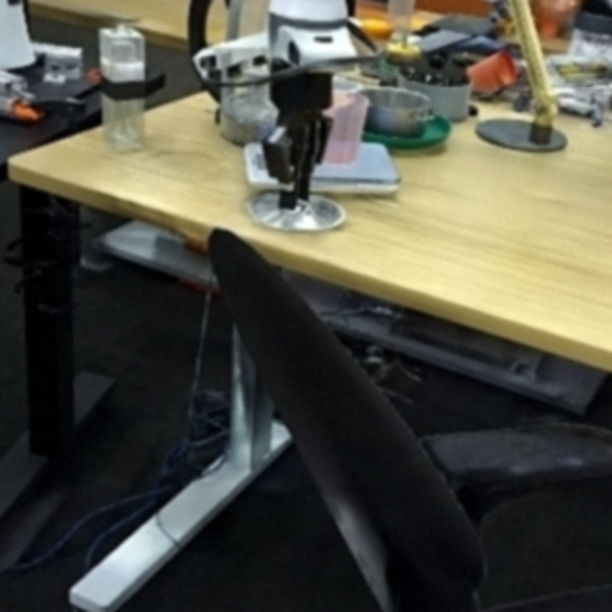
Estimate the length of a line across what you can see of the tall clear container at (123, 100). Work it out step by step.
Physical size ≈ 16.2 cm
Opposite edges: (121, 25), (125, 150)
Apparent size = √((125 − 121)² + (150 − 25)²) = 125 px
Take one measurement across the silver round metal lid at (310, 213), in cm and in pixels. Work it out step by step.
Physical size ≈ 11.8 cm
Opposite edges: (249, 213), (345, 213)
Apparent size = 345 − 249 = 96 px
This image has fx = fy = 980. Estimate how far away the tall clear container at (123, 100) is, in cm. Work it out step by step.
Distance = focal length × physical size / apparent size = 980 × 16.2 / 125 = 127.0 cm
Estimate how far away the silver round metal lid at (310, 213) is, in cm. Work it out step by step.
Distance = focal length × physical size / apparent size = 980 × 11.8 / 96 = 120.5 cm
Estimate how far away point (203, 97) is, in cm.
159.9
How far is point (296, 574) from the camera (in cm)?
179.4
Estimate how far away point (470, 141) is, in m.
1.54
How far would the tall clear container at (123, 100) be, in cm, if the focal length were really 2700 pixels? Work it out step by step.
Distance = focal length × physical size / apparent size = 2700 × 16.2 / 125 = 349.9 cm
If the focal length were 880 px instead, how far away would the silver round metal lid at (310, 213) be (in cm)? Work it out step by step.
Distance = focal length × physical size / apparent size = 880 × 11.8 / 96 = 108.2 cm
